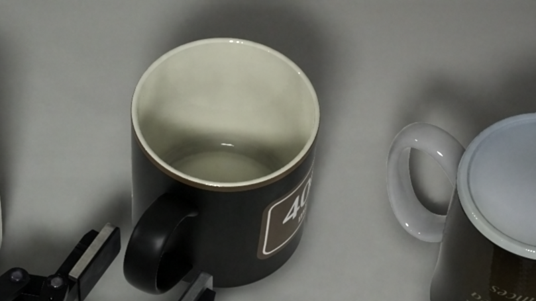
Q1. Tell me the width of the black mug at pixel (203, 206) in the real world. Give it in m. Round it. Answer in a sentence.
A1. I'd put it at 0.1 m.

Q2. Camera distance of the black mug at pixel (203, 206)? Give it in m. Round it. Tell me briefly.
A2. 1.2 m, roughly.

